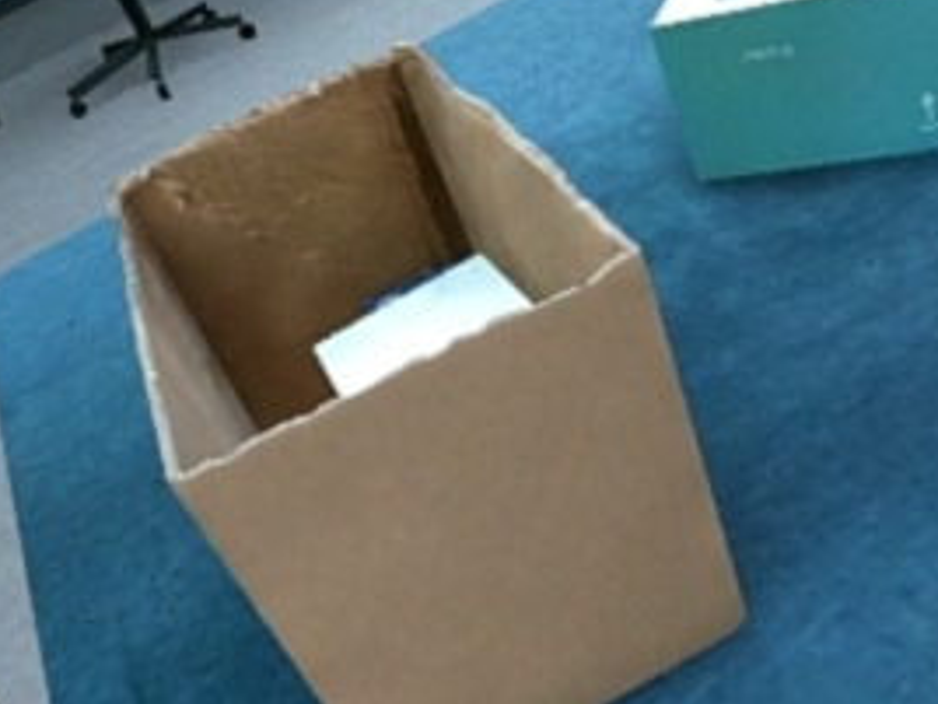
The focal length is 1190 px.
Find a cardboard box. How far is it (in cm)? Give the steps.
Position in the image: (512, 464)
Edge pixels: (203, 529), (650, 284)
Size in pixels = √((650 − 203)² + (529 − 284)²) = 510 px
True size ≈ 14.1 cm
Depth = focal length × true size ÷ size in pixels = 1190 × 14.1 ÷ 510 = 32.9 cm
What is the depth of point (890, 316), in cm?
51.2
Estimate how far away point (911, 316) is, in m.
0.507
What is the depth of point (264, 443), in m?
0.322
